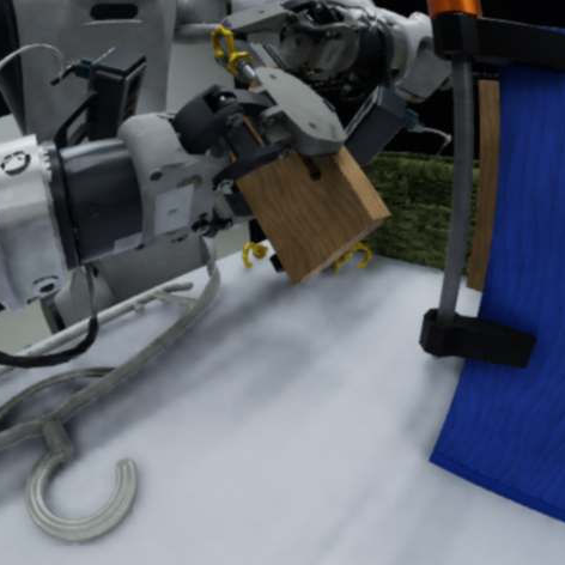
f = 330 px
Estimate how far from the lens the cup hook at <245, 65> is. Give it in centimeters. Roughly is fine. 20 centimetres
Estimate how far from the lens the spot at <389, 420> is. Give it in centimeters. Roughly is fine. 17 centimetres
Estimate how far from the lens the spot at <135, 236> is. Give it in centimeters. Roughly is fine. 14 centimetres
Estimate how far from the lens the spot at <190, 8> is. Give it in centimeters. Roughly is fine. 45 centimetres
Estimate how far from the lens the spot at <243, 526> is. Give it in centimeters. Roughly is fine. 11 centimetres
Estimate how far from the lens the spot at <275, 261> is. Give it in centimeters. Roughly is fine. 24 centimetres
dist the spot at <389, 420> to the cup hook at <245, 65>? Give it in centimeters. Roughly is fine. 25 centimetres
